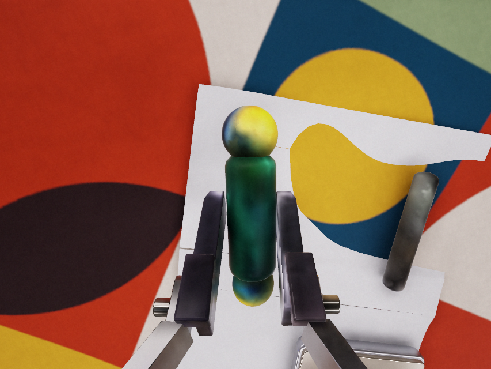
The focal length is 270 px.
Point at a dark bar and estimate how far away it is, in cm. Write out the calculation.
Location: (411, 233)
Edges: (392, 290), (428, 172)
Apparent size = sqrt((428 - 392)^2 + (290 - 172)^2) = 123 px
Physical size: about 8.9 cm
Depth = focal length * physical size / apparent size = 270 * 8.9 / 123 = 19.5 cm
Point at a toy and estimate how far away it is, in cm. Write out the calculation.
Location: (254, 240)
Edges: (249, 105), (249, 306)
Apparent size = 306 - 105 = 201 px
Physical size: about 9.4 cm
Depth = focal length * physical size / apparent size = 270 * 9.4 / 201 = 12.6 cm
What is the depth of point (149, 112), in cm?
18.7
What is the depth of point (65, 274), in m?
0.212
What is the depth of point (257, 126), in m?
0.113
